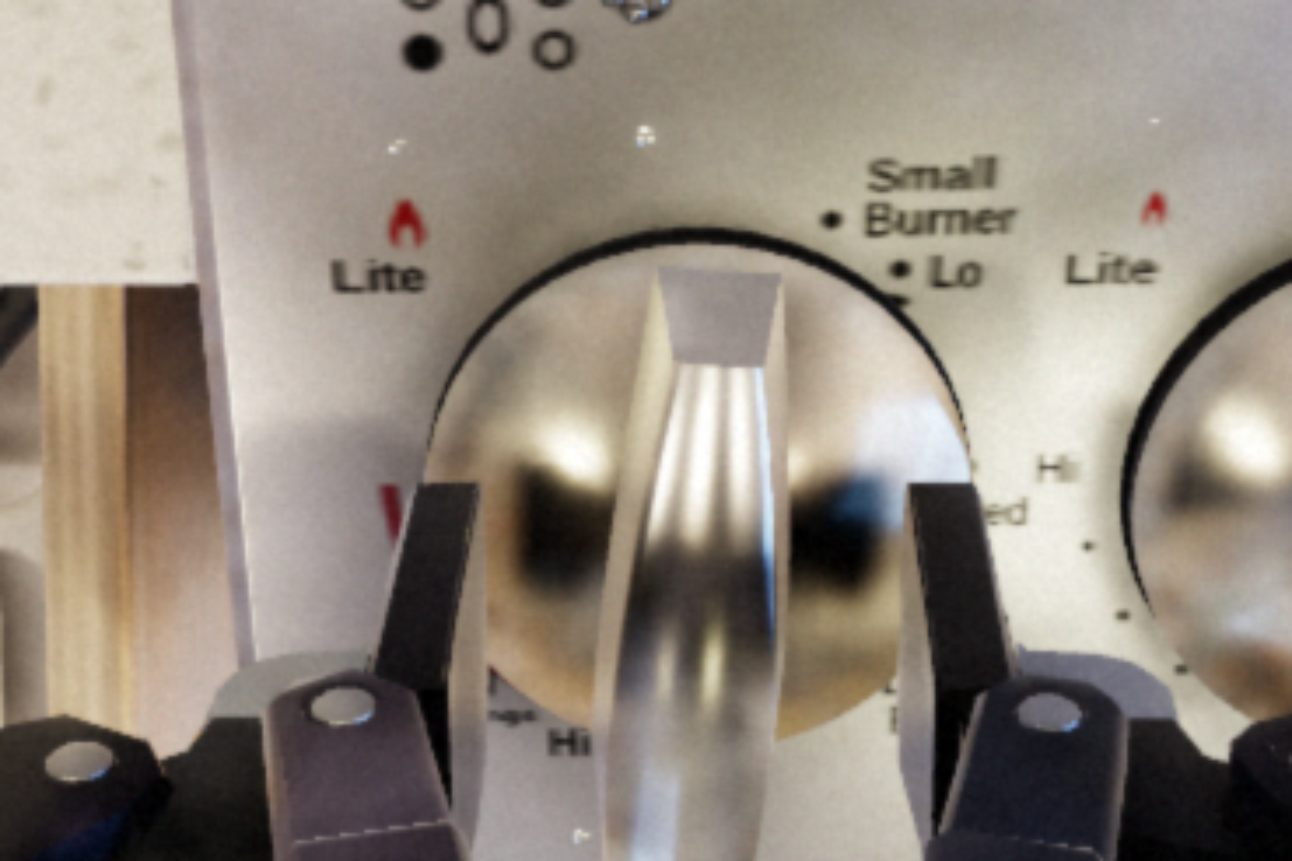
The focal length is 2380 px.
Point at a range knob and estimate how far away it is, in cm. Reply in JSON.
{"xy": [740, 470], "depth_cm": 19.9}
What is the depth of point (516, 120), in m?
0.222
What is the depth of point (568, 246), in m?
0.228
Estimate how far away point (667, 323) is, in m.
0.205
